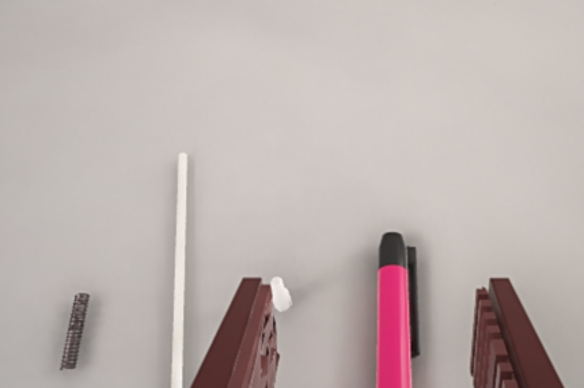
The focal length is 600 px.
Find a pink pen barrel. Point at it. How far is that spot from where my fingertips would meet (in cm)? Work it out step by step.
Where the fingertips would meet: pixel (375, 326), depth ≈ 12.3 cm
Pink pen barrel: pixel (398, 354), depth ≈ 17.4 cm
Ahead = object depth − fingertip depth = 17.4 − 12.3 = 5.1 cm
Right of the fingertips ≈ 0.7 cm
Down from the fingertips ≈ 2.0 cm
Total distance = √(ahead² + right² + down²) = √(5.1² + 0.7² + 2.0²) = 5.5 cm
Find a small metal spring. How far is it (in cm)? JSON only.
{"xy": [74, 347], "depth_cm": 18.4}
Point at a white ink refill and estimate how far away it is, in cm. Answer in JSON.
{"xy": [182, 160], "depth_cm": 22.1}
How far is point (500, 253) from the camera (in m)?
0.204
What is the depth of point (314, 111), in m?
0.239
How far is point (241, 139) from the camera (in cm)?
23.1
